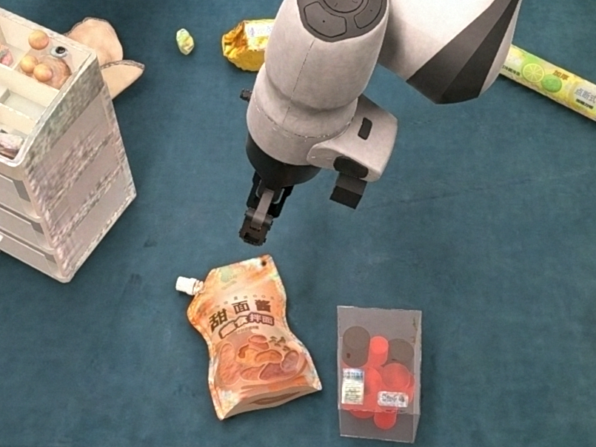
**Question:** Is it the case that pixel (x=186, y=7) lies farther from the camera than the orange spouted pouch located at (x=255, y=306)? Reply YES or NO.
**Answer:** YES

**Question:** Compute the depth of the clear box located at (x=392, y=362) in camera coordinates. Roughly is fine.
**Answer:** approx. 1.03 meters

**Question:** How distant is the orange spouted pouch located at (x=255, y=306) from the clear box located at (x=392, y=362)? Roughly is fine.
**Answer:** approx. 0.17 meters

**Question:** What's the straight distance from pixel (x=555, y=305) over to pixel (x=447, y=272)? Roughly is fine.
**Answer:** approx. 0.12 meters

**Question:** I'd like the distance from the camera to pixel (x=562, y=69). Roughly is fine.
**Answer:** approx. 1.29 meters

**Question:** I want to know how far pixel (x=420, y=365) is from the camera. Roughly is fine.
**Answer:** approx. 1.03 meters

**Question:** Please give distance of pixel (x=419, y=56) from pixel (x=420, y=365). Roughly is fine.
**Answer:** approx. 0.32 meters

